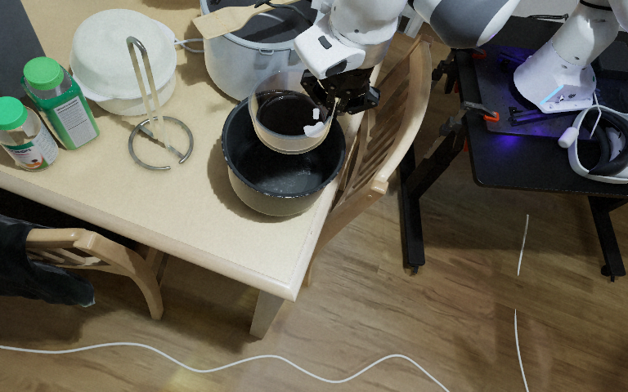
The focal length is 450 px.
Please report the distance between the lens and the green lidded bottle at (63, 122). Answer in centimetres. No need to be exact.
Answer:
The z-distance from the camera to the green lidded bottle at (63, 122) is 85cm.
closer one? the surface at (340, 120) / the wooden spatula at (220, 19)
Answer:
Between the surface at (340, 120) and the wooden spatula at (220, 19), the lens is nearest to the wooden spatula at (220, 19).
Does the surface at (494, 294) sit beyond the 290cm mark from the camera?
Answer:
no
